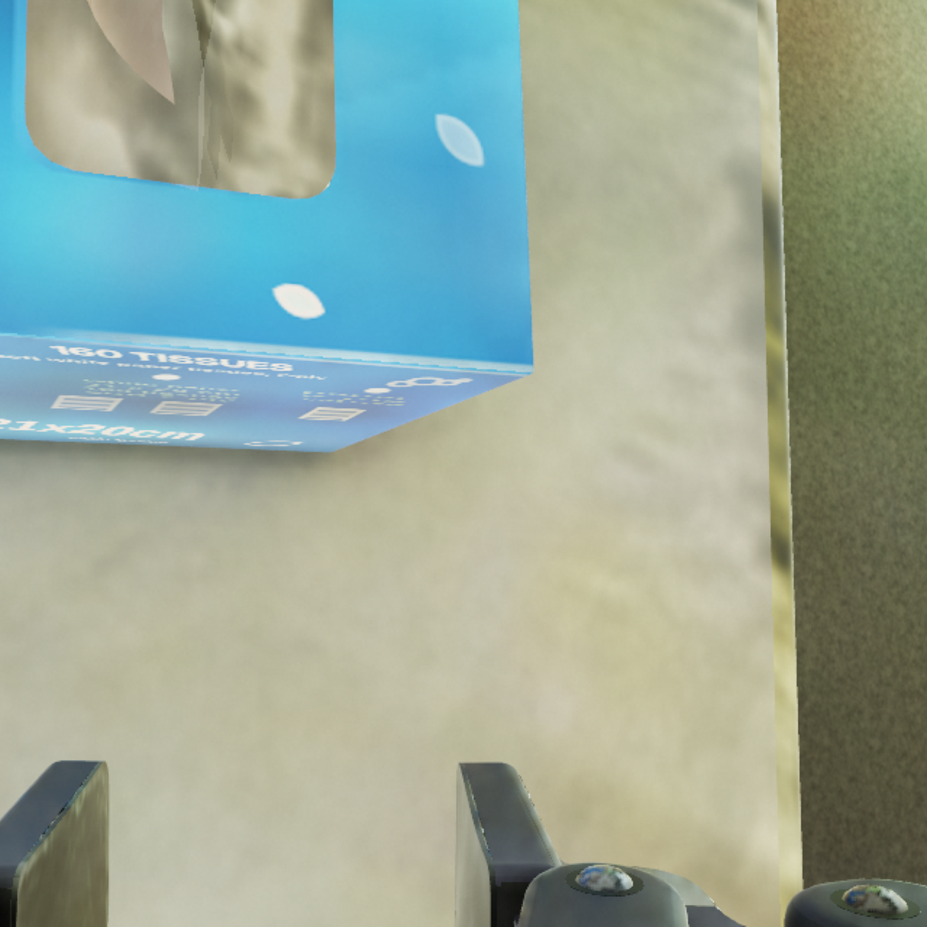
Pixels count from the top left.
Sideways adjustment for the spot at pixel <765, 601>?
(a) right 0.13 m
(b) left 0.13 m
(a)

How far are the fingers' ends from the spot at pixel <420, 830>?
(a) 0.25 m
(b) 0.14 m
(b)

Please give the horizontal and the vertical move that line up the jaws with the spot at pixel <454, 638>.
(a) left 0.04 m, then up 0.00 m
(b) right 0.04 m, then up 0.00 m
(b)

Tell me whether the jaws would still fall short of the spot at pixel <765, 601> once pushed 0.1 m along their axis.
(a) No
(b) Yes
(b)

How far ahead of the fingertips is the spot at pixel <454, 638>, measured along the gripper's pointing direction?
(a) 0.28 m
(b) 1.02 m
(c) 0.14 m
(d) 0.53 m
(c)

